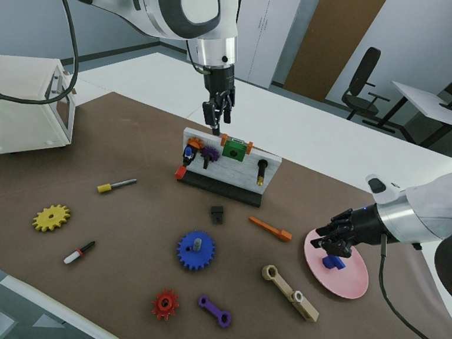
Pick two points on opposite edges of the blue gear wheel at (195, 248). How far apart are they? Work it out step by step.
Physical span ~ 10.5 cm
Opposite edges: (195, 230), (195, 270)
Apparent span = 270 - 230 = 40 px
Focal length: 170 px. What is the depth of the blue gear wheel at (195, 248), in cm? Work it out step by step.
Distance = focal length * physical span / apparent span = 170 * 10.5 / 40 = 44.6 cm
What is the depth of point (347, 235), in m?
0.364
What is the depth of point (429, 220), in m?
0.259
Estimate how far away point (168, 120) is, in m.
0.899
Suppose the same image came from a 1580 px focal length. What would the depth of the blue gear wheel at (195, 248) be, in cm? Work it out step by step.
Distance = focal length * physical span / apparent span = 1580 * 10.5 / 40 = 414.8 cm
